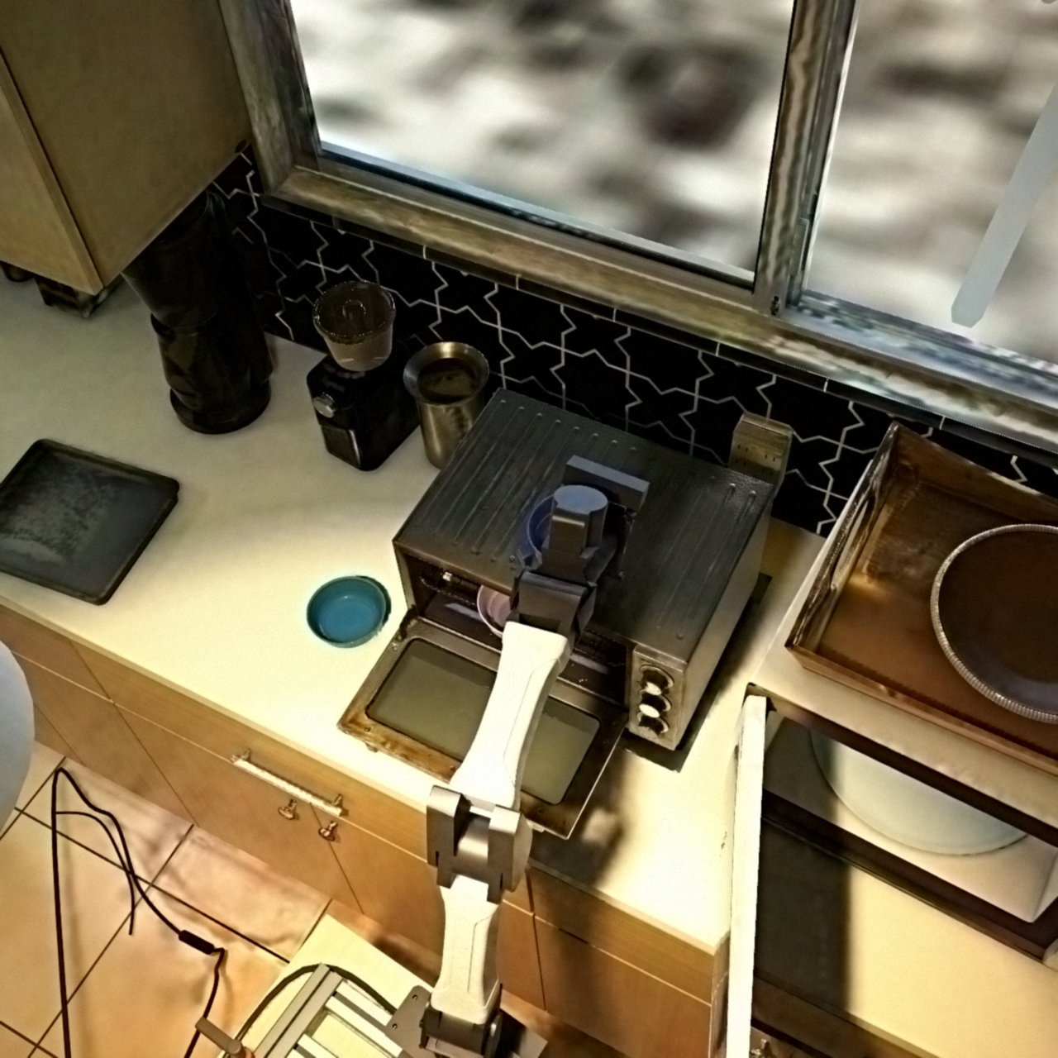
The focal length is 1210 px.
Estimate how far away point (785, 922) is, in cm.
150.9
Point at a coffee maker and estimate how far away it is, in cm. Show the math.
Position in the image: (211, 294)
Opposite edges: (153, 330), (253, 299)
Apparent span = √((253 − 153)² + (330 − 299)²) = 105 px
Physical span ≈ 16.1 cm
Depth = focal length × physical span / apparent span = 1210 × 16.1 / 105 = 185.5 cm
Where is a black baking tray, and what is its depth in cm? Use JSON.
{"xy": [102, 527], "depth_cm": 191.5}
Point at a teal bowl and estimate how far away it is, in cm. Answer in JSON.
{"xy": [350, 616], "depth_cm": 179.5}
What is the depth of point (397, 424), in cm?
194.5
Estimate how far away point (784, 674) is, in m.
1.369
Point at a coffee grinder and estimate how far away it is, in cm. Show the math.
Position in the image: (358, 405)
Opposite edges: (348, 281), (371, 470)
Apparent span = √((371 − 348)² + (470 − 281)²) = 190 px
Physical span ≈ 30.3 cm
Depth = focal length × physical span / apparent span = 1210 × 30.3 / 190 = 193.0 cm
